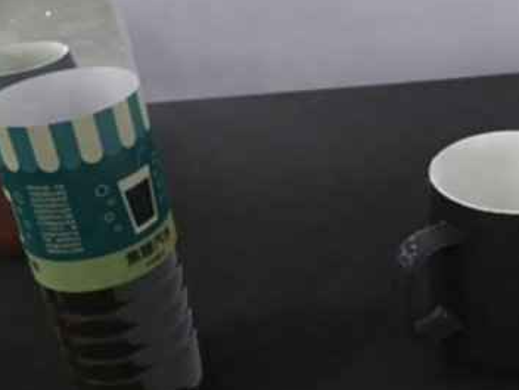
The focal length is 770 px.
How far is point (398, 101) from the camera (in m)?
0.680
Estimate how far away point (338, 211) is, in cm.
52.0
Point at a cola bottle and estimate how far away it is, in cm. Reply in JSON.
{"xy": [50, 114], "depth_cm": 27.9}
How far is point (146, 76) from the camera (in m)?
0.760
